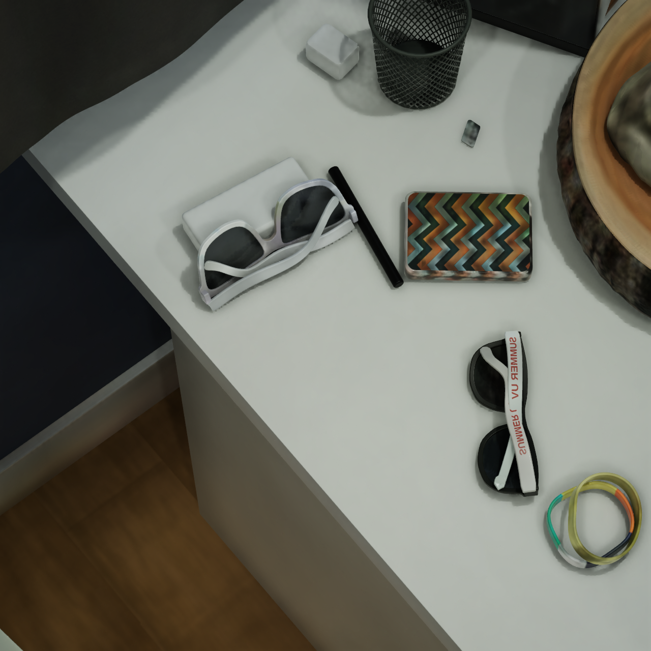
<question>How far from the camera would you say the looped band near (x=609, y=486) is?</question>
<answer>About 1.9 m</answer>
<question>If you measured straight from the looped band near (x=609, y=486) to the black marker pen near (x=338, y=182) with a ruler, what would you get?</question>
<answer>About 0.4 m</answer>
<question>What depth would a depth sensor at the camera report for the mesh pen cup near (x=417, y=81)?</question>
<answer>About 2.0 m</answer>
<question>How far does the camera sit from the white charger near (x=342, y=51)?</question>
<answer>About 2.1 m</answer>
<question>Range to the surface at (x=270, y=128)?</question>
<answer>About 2.1 m</answer>
<question>Can you tell how far the black marker pen near (x=338, y=182) is from the camera?</question>
<answer>About 2.0 m</answer>
<question>What's the z-distance of the chevron patterned case near (x=472, y=227) from the camera?</question>
<answer>About 2.0 m</answer>
<question>Depth estimate for the surface at (x=628, y=247), please.</question>
<answer>About 1.9 m</answer>
